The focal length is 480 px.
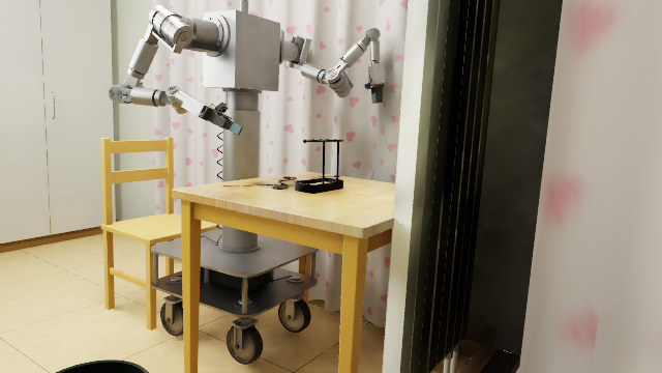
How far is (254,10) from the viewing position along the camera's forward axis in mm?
2576

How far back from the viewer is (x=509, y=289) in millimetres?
2149

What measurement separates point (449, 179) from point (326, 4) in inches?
49.05

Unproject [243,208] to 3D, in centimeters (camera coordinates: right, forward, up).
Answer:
(-27.2, 148.6, -6.9)

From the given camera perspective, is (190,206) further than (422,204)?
Yes

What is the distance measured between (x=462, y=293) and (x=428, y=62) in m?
0.948

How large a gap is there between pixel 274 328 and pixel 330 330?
0.884ft

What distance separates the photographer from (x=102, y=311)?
239.8cm

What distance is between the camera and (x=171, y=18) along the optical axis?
1.637m

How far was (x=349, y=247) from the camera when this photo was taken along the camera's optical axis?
1.308 metres

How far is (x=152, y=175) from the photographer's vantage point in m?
2.531

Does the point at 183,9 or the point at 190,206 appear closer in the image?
the point at 190,206

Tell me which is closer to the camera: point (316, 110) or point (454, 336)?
point (454, 336)

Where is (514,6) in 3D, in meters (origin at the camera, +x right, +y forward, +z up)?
(0.775, 2.016, 0.758)

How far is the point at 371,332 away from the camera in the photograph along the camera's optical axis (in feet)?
7.589

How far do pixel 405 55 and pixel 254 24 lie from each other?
848 mm

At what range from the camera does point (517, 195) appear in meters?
2.087
